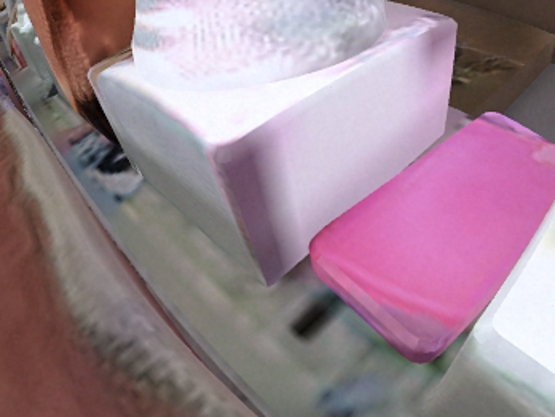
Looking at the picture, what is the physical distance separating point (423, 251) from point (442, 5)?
22.41 inches

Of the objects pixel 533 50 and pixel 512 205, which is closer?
pixel 512 205

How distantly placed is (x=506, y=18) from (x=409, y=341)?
597mm

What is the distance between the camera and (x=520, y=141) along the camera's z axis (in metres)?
0.17

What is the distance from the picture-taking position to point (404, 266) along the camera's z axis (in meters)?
0.13

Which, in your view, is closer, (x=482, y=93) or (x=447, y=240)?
(x=447, y=240)

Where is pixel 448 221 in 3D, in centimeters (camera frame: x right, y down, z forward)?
(6.6, 0.4, 14.1)

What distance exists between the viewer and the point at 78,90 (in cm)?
19.9

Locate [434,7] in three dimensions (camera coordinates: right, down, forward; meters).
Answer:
(0.239, -0.325, 0.531)

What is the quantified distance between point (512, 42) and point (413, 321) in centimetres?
48.9

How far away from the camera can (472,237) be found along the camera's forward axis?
5.29 inches

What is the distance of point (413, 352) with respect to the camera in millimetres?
114

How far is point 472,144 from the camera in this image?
0.556 feet

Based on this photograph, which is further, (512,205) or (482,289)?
(512,205)

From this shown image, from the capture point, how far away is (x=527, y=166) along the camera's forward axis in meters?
0.15

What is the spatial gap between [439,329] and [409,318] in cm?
1.1

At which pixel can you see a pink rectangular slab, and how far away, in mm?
(487, 200), 145 mm

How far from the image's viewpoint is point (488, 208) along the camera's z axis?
14.2 centimetres
